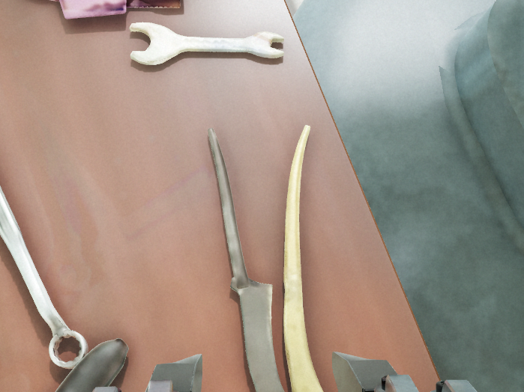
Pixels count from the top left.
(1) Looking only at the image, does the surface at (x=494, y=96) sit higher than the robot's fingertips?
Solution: Yes
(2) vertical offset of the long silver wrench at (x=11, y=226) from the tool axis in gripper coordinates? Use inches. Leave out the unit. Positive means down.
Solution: -1.7
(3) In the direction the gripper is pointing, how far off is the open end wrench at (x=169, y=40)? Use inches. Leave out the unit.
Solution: 4.6
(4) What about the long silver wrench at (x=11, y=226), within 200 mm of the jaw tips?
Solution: Yes
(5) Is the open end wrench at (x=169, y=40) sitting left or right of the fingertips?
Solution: left
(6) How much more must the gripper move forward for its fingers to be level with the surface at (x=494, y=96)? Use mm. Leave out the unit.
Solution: 267
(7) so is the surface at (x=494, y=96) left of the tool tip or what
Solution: No
